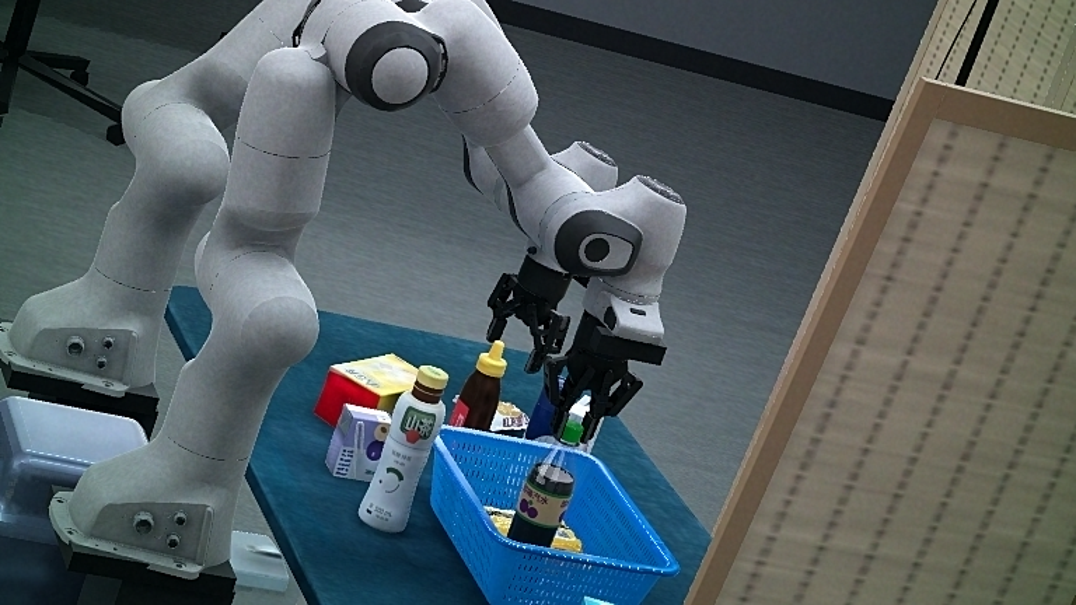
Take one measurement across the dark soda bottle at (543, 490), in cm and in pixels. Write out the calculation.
Actual span ≈ 6.1 cm
Endpoints: (524, 484), (570, 499)
Apparent span = √((570 − 524)² + (499 − 484)²) = 48 px
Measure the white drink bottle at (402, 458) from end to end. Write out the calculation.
Actual span ≈ 20.2 cm
Endpoints: (378, 529), (428, 387)
Apparent span = √((428 − 378)² + (529 − 387)²) = 151 px
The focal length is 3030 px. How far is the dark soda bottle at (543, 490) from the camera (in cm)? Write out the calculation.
Depth = focal length × actual span / apparent span = 3030 × 6.1 / 48 = 385.1 cm
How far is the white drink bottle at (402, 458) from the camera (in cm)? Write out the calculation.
Depth = focal length × actual span / apparent span = 3030 × 20.2 / 151 = 405.3 cm
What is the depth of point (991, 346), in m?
3.011
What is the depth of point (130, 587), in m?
3.588
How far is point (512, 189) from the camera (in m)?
3.740
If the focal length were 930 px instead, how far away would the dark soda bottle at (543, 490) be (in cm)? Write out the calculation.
Depth = focal length × actual span / apparent span = 930 × 6.1 / 48 = 118.2 cm
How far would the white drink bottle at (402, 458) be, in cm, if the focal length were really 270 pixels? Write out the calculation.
Depth = focal length × actual span / apparent span = 270 × 20.2 / 151 = 36.1 cm
